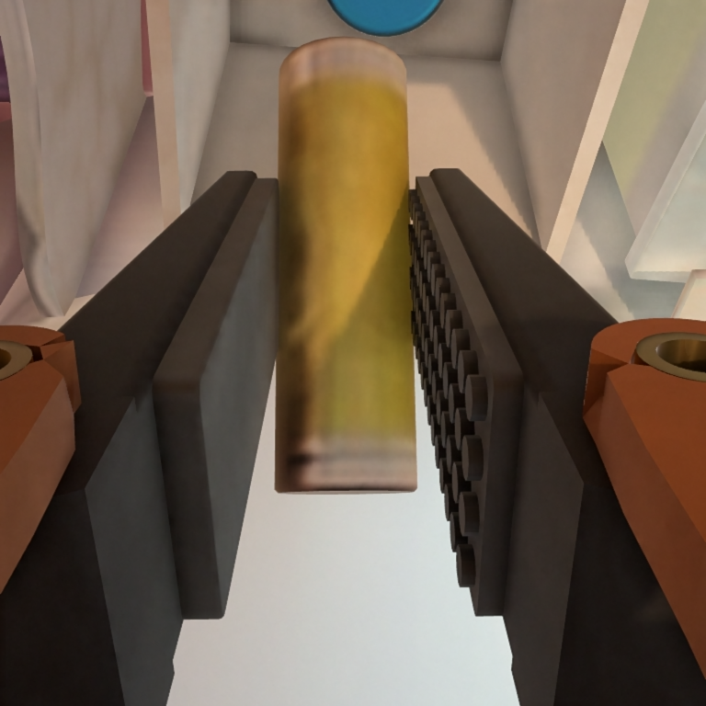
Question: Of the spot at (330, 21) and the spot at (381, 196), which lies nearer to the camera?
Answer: The spot at (381, 196).

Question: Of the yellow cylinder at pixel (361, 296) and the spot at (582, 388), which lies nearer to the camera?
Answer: The spot at (582, 388).

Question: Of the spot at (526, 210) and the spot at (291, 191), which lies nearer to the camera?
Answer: The spot at (291, 191).

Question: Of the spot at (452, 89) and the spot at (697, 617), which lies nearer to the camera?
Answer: The spot at (697, 617).

